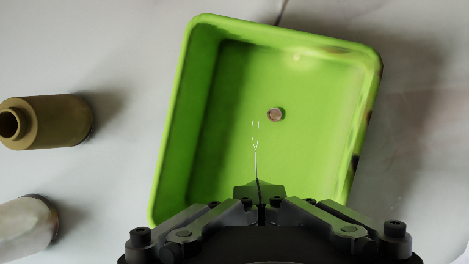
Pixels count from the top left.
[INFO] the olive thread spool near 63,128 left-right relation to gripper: left
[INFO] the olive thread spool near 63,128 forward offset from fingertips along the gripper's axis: 68 mm
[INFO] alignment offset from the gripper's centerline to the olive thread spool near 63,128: 143 mm to the left / 20 mm up
